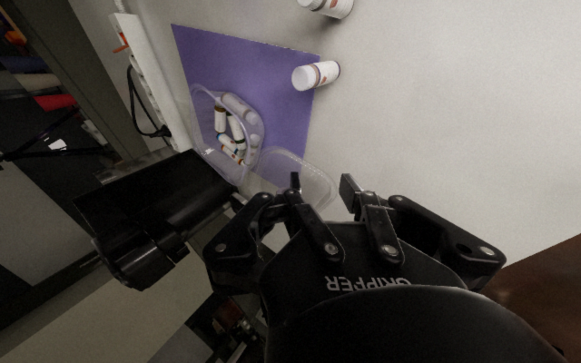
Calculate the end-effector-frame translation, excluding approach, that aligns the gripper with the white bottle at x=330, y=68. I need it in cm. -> right by 1.6, up by 10.3
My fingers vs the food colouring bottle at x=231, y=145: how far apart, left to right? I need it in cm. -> left by 15.7
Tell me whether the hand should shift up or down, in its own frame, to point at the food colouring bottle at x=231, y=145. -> down
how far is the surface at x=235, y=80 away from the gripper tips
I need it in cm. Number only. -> 26.1
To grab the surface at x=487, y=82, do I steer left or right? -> right
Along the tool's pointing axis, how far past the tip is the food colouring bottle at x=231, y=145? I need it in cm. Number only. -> 23.0
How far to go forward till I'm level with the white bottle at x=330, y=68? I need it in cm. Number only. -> 6.8
